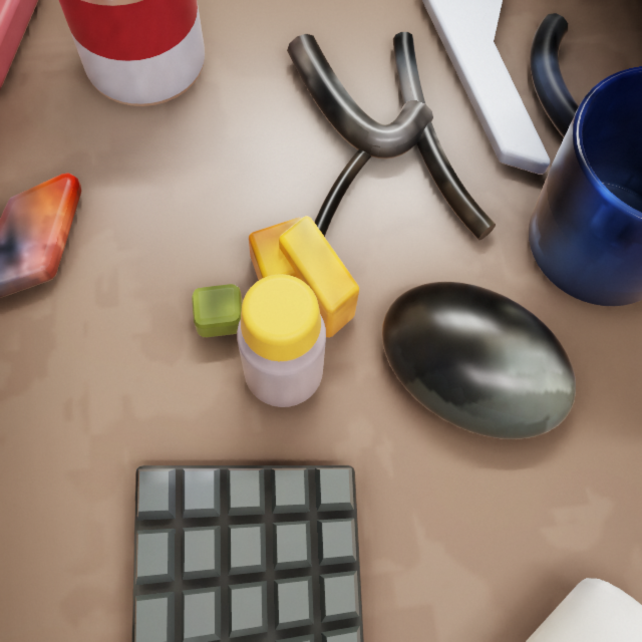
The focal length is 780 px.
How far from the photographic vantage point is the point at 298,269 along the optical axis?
0.364 meters

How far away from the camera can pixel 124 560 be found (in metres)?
0.344

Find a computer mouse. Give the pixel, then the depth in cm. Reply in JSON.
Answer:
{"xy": [477, 341], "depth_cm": 34.9}

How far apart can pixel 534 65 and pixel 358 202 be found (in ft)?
0.429

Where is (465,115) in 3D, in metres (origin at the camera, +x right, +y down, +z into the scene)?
(0.082, -0.115, 0.441)

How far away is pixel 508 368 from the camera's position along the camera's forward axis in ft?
1.136

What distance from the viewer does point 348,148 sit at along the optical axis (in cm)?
43.0

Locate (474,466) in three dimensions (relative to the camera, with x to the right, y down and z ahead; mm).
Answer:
(72, 68, 364)

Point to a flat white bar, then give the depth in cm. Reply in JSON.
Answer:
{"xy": [514, 132], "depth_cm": 42.1}

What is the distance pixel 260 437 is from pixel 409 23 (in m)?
0.264

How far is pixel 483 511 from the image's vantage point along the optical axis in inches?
14.04

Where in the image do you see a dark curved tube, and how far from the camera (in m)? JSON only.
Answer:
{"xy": [323, 76], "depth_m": 0.426}

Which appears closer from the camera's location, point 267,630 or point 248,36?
point 267,630

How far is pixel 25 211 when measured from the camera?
1.290ft

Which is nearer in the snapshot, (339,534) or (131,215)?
(339,534)

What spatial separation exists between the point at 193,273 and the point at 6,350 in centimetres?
9.7

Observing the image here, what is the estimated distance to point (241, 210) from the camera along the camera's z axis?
413 millimetres

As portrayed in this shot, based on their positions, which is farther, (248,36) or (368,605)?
(248,36)

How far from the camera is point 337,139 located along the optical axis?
0.432 m

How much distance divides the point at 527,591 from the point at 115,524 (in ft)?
0.605

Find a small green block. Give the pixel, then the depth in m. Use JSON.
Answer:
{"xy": [226, 308], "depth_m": 0.371}
